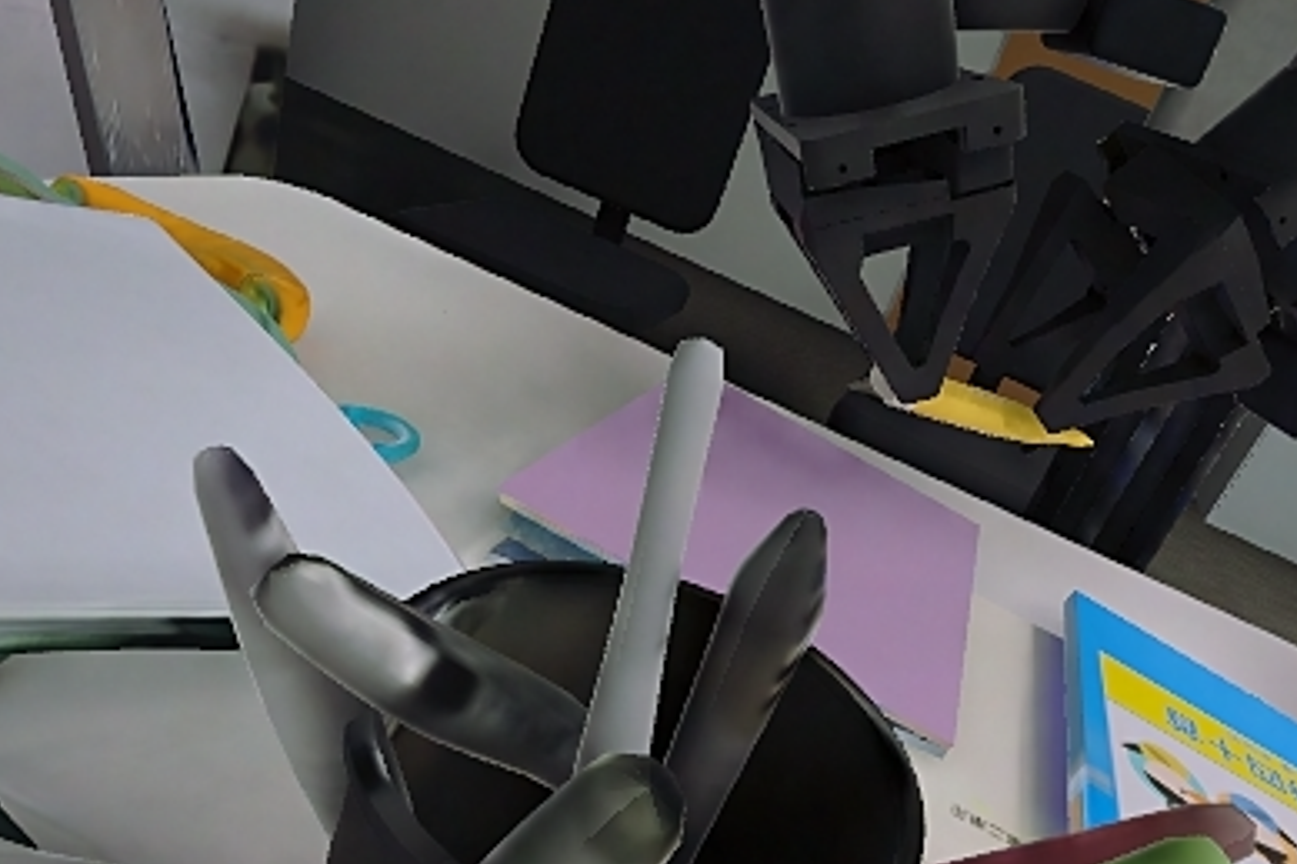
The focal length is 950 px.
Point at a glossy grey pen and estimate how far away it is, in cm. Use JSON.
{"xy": [385, 638], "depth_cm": 10.6}
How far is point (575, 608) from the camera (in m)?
0.169
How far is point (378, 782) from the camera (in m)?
0.109
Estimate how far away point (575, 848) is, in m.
0.085
